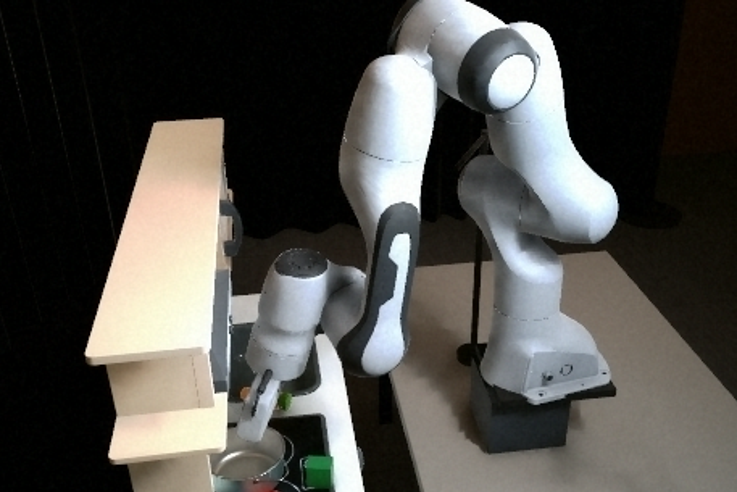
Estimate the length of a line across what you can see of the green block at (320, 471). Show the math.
Real size ≈ 4.6 cm
Endpoints: (320, 456), (320, 488)
Apparent size = 488 − 456 = 32 px
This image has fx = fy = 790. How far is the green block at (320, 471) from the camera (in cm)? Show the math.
Distance from the camera = focal length × real size / apparent size = 790 × 4.6 / 32 = 113.6 cm
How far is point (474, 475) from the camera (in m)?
1.352
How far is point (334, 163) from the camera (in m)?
3.071
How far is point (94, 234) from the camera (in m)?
2.793
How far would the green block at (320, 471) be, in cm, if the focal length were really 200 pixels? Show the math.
Distance from the camera = focal length × real size / apparent size = 200 × 4.6 / 32 = 28.7 cm
